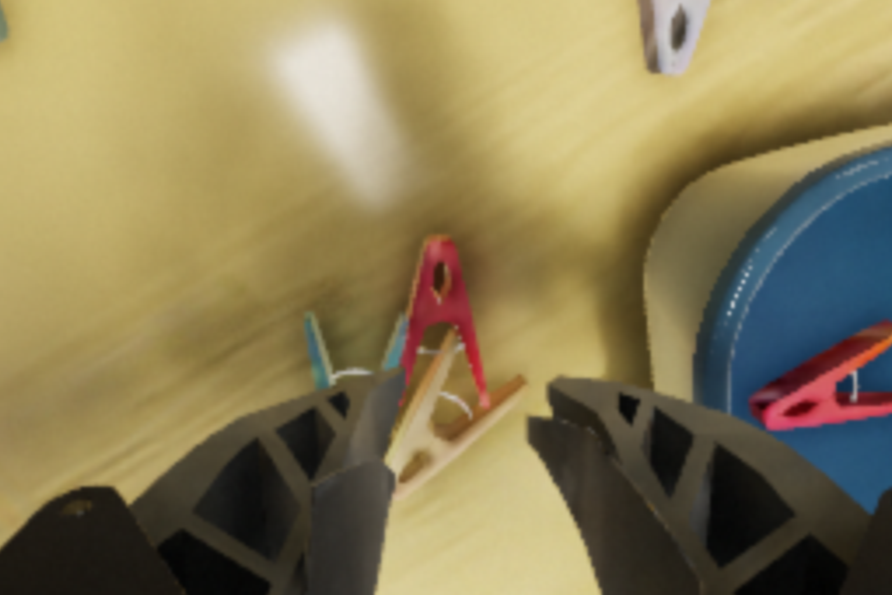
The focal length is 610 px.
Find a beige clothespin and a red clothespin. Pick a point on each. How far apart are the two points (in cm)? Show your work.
Beige clothespin: at (421, 460), depth ≈ 19.1 cm
Red clothespin: at (792, 404), depth ≈ 19.8 cm
Offset in the image plane ≈ 12.2 cm
Depth offset = 19.8 − 19.1 = 0.7 cm
Distance = √(offset in the image plane² + depth offset²) = √(12.2² + 0.7²) = 12.2 cm
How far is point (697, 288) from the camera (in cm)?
14.3
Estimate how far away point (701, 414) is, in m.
0.090
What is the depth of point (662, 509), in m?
0.067
